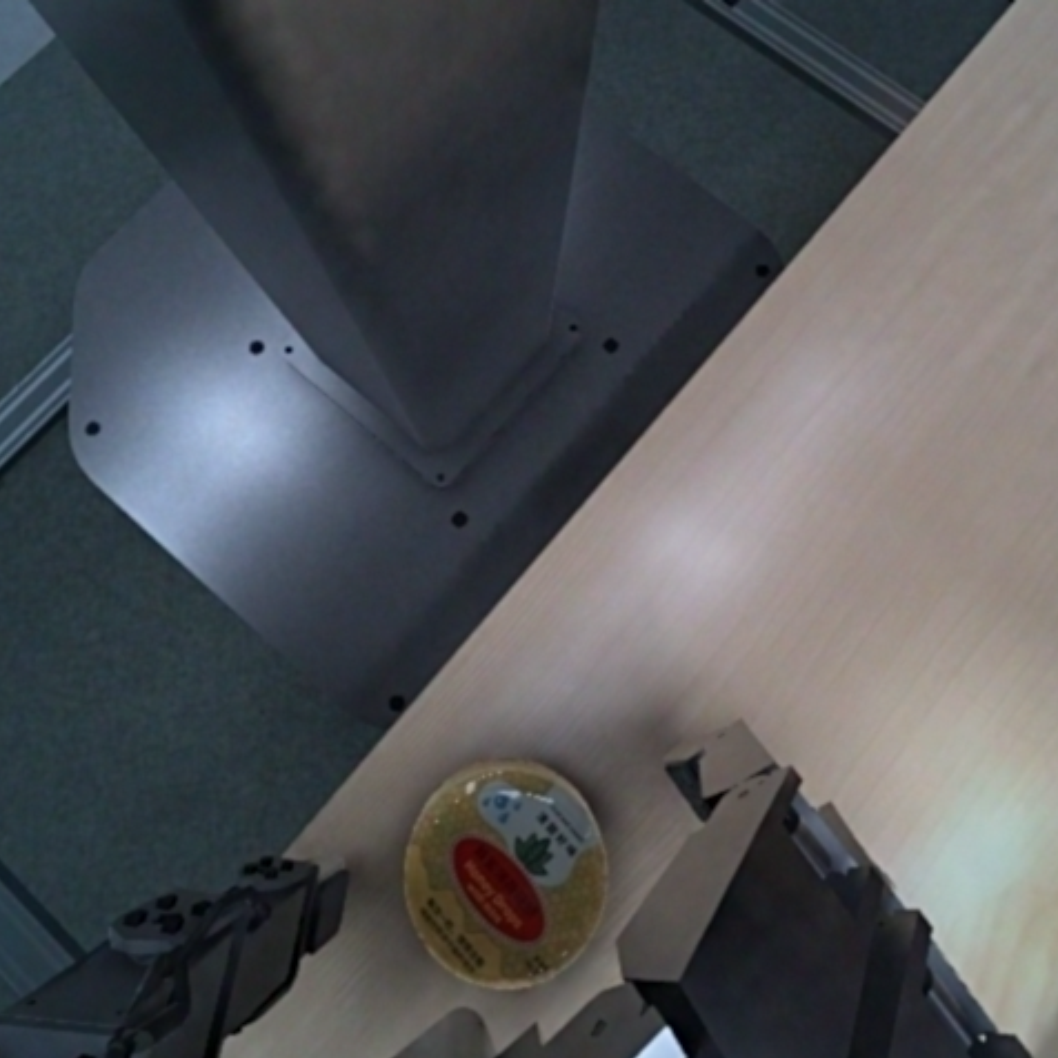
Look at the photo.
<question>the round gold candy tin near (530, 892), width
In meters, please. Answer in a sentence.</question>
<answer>To grasp the round gold candy tin near (530, 892), the gripper must open about 0.071 meters.</answer>
